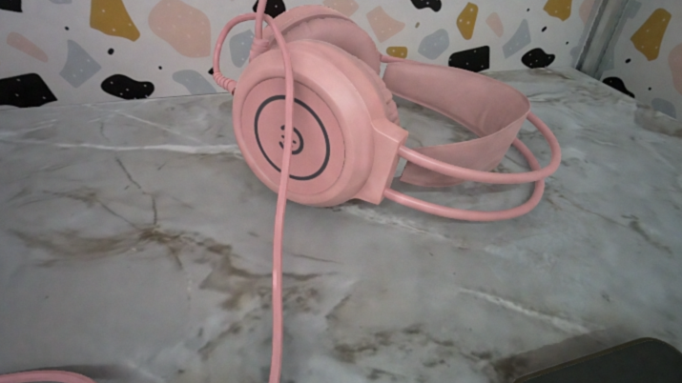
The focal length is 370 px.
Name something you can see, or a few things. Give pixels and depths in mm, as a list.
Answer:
- pink headphones (343, 158): 199 mm
- pink cable (290, 122): 175 mm

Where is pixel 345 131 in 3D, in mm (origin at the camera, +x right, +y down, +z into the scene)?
(2, -31, 188)

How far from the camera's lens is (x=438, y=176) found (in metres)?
0.223

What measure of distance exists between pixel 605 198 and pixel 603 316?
10.6cm

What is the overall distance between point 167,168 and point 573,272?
273 mm

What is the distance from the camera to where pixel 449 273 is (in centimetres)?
20.4

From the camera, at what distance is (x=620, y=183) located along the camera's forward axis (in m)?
0.270

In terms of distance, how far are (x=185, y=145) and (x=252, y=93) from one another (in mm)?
122

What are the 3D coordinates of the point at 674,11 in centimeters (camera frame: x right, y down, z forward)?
(36.4, -19.7, 39.5)

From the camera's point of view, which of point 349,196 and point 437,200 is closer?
point 349,196

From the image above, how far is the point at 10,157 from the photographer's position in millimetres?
284

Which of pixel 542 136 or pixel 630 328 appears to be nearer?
pixel 630 328

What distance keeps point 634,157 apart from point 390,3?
0.908 feet

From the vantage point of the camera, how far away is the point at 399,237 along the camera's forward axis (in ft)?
0.736

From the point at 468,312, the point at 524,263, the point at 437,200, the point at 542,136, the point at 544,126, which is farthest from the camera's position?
the point at 542,136

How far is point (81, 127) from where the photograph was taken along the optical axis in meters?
0.321

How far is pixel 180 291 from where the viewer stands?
0.633 feet

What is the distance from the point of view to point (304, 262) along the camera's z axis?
0.209 m
